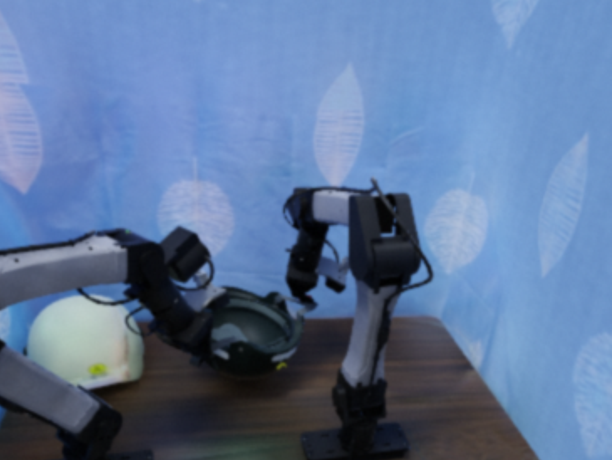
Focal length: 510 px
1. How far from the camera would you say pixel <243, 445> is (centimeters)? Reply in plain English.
Pixel <243, 445> sits about 89.3 centimeters away.
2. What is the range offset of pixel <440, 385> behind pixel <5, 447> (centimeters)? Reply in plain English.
Roughly 25.9 centimeters.
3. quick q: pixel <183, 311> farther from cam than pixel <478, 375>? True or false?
False
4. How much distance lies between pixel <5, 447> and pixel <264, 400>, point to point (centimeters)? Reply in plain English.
It comes to 47.0 centimeters.
